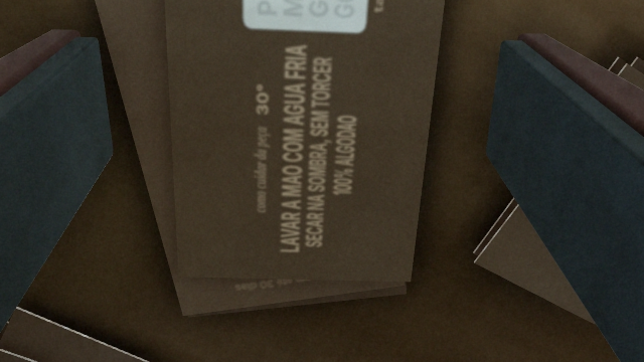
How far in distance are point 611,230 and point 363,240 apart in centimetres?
7.5

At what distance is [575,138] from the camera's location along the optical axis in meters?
0.07

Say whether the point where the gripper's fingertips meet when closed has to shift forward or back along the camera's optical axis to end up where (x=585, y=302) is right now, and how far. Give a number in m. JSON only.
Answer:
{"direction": "back", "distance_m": 0.038}

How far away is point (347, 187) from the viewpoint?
132mm

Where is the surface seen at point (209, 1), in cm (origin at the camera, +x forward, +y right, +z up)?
(11.6, -2.0, 3.2)

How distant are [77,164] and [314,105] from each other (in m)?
0.05

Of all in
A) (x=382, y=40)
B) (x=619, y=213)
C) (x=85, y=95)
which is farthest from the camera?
(x=382, y=40)

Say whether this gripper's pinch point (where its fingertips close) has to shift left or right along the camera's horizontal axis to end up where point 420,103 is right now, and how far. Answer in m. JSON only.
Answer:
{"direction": "right", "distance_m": 0.022}

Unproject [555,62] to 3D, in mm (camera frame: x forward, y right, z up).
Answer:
(87, 31, 16)

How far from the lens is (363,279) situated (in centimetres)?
14.1

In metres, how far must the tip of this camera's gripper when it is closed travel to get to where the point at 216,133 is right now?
0.03

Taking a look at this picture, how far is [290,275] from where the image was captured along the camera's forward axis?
0.14 metres

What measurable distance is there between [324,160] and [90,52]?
51 mm

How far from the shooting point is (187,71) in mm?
121

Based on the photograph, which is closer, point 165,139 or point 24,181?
point 24,181

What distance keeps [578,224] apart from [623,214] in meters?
0.01

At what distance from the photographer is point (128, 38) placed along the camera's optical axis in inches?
4.73

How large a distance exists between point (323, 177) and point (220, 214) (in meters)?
0.02

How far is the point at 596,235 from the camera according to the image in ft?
0.23

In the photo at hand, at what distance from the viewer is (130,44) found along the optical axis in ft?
0.40

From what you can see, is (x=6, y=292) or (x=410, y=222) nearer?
(x=6, y=292)

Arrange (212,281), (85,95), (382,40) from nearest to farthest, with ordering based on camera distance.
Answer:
(85,95) → (382,40) → (212,281)

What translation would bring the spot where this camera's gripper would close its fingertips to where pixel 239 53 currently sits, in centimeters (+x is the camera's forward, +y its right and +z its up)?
(1.1, -1.2, 0.8)

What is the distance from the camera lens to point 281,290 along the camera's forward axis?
0.14 metres

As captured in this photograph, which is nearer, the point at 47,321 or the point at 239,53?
the point at 239,53

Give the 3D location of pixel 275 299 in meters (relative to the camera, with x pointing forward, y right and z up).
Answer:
(0.145, -0.010, -0.026)
